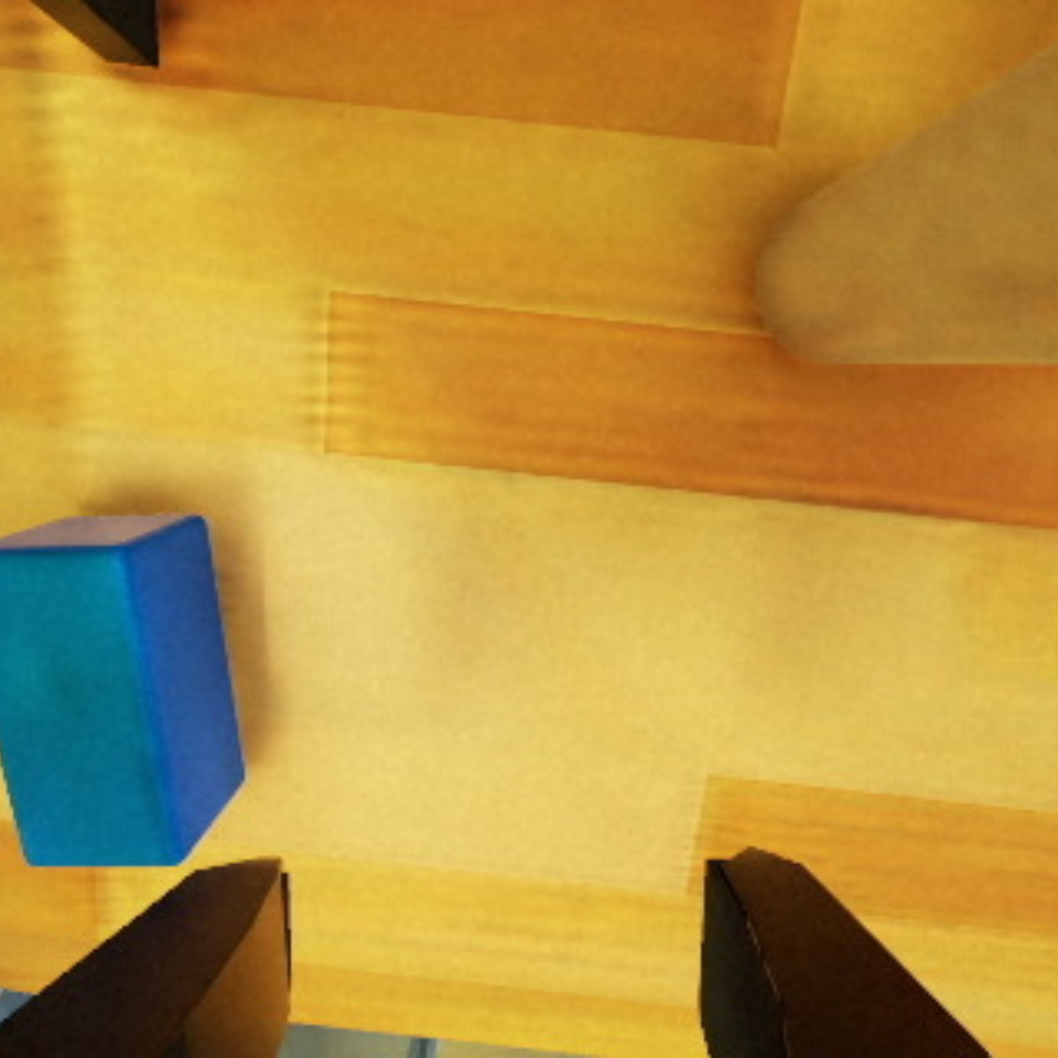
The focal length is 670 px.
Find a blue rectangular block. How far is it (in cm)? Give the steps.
Position in the image: (123, 649)
Endpoints: (74, 516), (128, 866)
Size in pixels = sqrt((128 - 74)^2 + (866 - 516)^2) = 354 px
True size ≈ 6.2 cm
Distance = focal length * true size / size in pixels = 670 * 6.2 / 354 = 11.7 cm
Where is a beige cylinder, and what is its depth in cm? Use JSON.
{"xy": [983, 236], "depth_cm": 5.7}
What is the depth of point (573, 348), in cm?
12.2
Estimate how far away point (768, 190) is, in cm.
11.5
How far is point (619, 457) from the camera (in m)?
0.127
